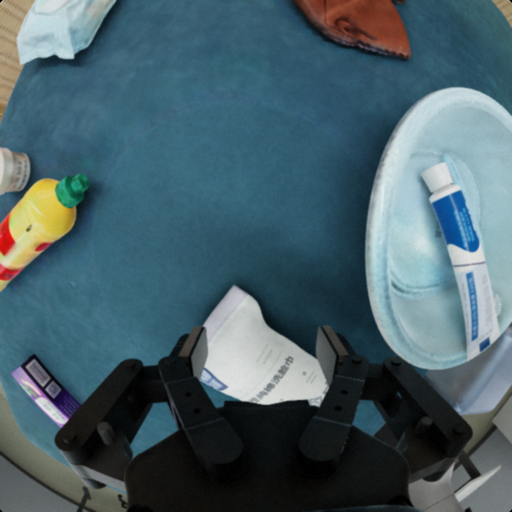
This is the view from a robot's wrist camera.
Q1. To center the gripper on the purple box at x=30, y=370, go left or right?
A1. left

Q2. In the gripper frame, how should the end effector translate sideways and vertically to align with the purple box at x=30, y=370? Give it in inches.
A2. left 13.2in; down 5.1in

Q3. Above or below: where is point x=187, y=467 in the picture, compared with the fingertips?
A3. below

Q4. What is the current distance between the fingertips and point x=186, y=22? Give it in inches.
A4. around 11.9in

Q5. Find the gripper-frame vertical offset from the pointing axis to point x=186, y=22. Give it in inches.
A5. up 11.2in

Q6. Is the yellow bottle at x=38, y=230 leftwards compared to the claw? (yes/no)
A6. yes

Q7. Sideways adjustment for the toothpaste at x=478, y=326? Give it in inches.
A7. right 8.6in

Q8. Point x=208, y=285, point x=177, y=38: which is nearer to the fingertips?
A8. point x=208, y=285

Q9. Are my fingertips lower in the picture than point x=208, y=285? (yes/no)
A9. yes

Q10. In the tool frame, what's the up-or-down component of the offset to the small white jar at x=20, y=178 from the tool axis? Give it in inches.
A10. up 5.2in

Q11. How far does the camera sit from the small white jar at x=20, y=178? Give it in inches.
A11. around 7.2in

